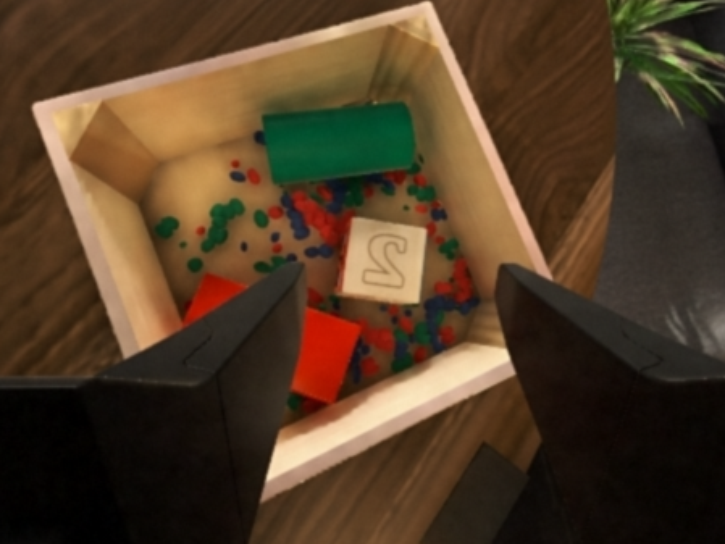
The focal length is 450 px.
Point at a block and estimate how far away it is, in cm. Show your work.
Pixel: (375, 249)
Endpoints: (339, 255), (424, 267)
Apparent span = sqrt((424 - 339)**2 + (267 - 255)**2) = 86 px
Real span ~ 3.5 cm
Distance = focal length * real span / apparent span = 450 * 3.5 / 86 = 18.3 cm
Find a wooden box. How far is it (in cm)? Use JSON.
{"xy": [180, 131], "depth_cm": 17.2}
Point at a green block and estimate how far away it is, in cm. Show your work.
Pixel: (291, 157)
Endpoints: (266, 150), (413, 131)
Apparent span = sqrt((413 - 266)**2 + (150 - 131)**2) = 148 px
Real span ~ 5.8 cm
Distance = focal length * real span / apparent span = 450 * 5.8 / 148 = 17.6 cm
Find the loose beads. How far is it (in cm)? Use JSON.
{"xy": [328, 233], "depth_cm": 19.6}
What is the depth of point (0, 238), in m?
0.180
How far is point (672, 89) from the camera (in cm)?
87.3
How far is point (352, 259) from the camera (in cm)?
17.0
